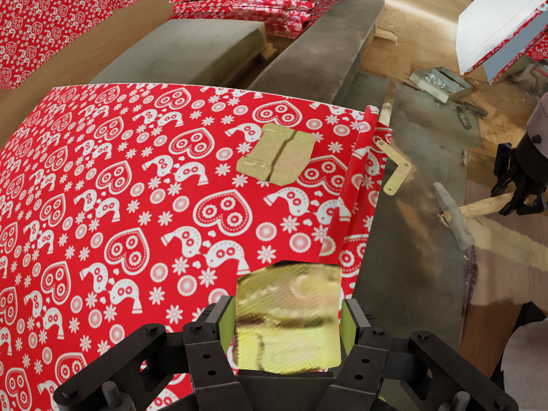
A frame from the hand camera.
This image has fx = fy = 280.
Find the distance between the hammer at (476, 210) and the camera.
Approx. 36.5 cm.
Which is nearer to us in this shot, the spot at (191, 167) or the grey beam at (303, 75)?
The spot at (191, 167).
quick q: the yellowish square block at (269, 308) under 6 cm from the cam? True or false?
False.
